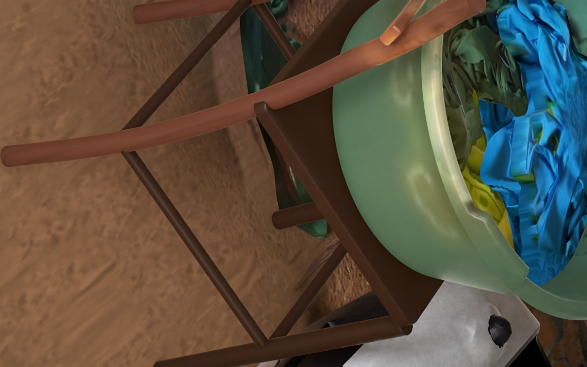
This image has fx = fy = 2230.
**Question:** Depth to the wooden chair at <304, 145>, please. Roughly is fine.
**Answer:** About 279 cm.

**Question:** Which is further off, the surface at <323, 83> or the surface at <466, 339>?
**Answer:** The surface at <466, 339>.

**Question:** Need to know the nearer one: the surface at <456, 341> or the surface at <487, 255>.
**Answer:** The surface at <487, 255>.

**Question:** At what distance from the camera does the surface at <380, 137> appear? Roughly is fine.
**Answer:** About 275 cm.

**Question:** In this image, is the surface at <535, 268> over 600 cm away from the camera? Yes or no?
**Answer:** No.

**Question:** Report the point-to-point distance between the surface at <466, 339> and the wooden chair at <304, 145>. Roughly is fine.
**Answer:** About 51 cm.

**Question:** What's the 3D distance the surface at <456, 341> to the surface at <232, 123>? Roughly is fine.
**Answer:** About 55 cm.

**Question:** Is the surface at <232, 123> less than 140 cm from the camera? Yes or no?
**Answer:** No.

